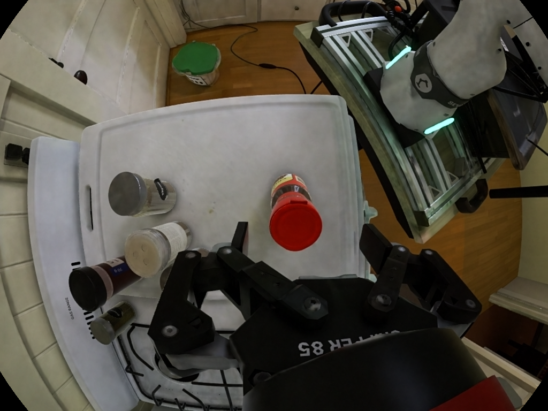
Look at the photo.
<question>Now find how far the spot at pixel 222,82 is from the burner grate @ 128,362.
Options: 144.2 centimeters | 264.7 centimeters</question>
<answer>144.2 centimeters</answer>
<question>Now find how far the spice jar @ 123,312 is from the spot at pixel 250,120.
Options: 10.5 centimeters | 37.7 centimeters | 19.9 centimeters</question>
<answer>37.7 centimeters</answer>
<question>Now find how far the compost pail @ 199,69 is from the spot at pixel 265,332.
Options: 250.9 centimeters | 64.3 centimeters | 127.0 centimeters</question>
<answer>127.0 centimeters</answer>
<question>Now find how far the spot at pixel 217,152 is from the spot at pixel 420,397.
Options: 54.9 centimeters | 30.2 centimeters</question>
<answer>30.2 centimeters</answer>
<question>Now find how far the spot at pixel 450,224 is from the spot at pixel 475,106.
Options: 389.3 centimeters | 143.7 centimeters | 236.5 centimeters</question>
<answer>143.7 centimeters</answer>
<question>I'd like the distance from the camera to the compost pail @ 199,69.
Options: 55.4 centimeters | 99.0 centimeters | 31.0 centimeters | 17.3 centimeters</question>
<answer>99.0 centimeters</answer>
